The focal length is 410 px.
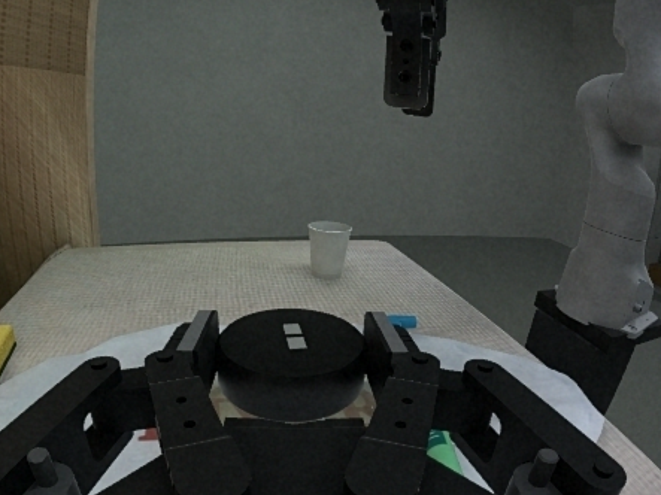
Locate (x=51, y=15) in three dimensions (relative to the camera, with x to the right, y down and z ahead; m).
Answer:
(-0.509, -0.461, 0.567)

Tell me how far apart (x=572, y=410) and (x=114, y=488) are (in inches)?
17.26

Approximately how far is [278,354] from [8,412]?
1.074 ft

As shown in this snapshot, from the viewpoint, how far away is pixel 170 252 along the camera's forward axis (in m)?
0.752

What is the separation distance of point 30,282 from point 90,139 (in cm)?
38.6

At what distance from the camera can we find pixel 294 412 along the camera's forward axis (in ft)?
0.399

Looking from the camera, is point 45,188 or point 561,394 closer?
point 561,394

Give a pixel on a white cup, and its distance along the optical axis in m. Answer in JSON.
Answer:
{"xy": [331, 246], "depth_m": 0.646}

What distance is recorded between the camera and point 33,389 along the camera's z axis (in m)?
0.308

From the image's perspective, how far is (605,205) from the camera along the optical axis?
0.508 m

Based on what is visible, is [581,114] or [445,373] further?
[581,114]

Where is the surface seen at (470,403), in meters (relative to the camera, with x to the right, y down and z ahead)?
(0.040, 0.042, 0.103)

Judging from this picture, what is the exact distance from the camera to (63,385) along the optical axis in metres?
0.084

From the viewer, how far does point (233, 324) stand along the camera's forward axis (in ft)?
0.500

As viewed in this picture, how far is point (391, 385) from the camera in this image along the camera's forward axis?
0.088m

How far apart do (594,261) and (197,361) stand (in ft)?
1.973

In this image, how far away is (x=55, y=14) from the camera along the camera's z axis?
22.83 inches

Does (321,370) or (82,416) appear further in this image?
(321,370)
